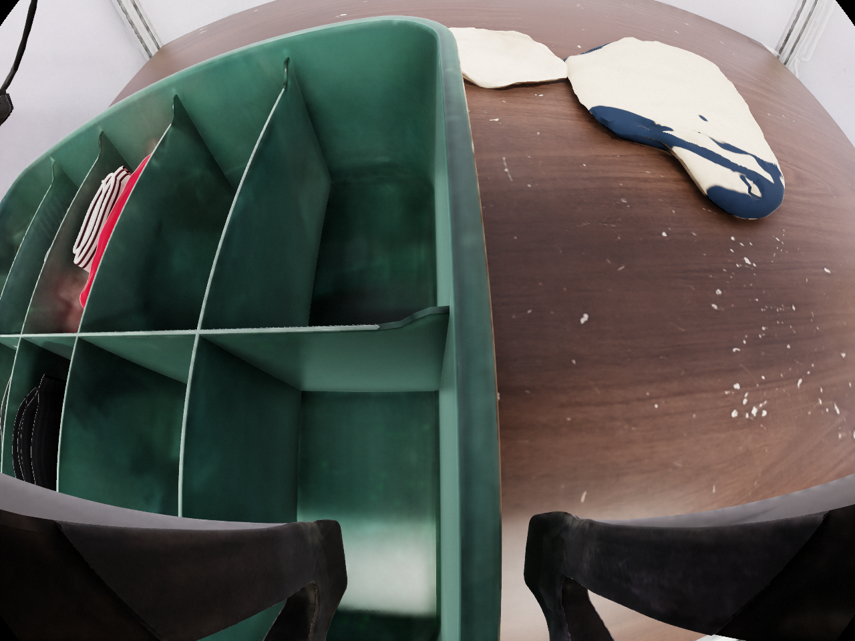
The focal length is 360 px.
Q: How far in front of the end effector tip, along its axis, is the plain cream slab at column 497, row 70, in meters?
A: 0.117 meters
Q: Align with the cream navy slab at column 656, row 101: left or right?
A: right
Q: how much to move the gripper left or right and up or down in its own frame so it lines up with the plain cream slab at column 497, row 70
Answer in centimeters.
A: right: 4.8 centimeters and up: 23.8 centimeters
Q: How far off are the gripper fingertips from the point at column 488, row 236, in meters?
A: 0.131 meters
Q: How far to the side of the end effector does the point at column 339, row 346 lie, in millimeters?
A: left: 22 millimeters
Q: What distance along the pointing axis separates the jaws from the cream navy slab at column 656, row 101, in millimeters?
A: 94 millimeters
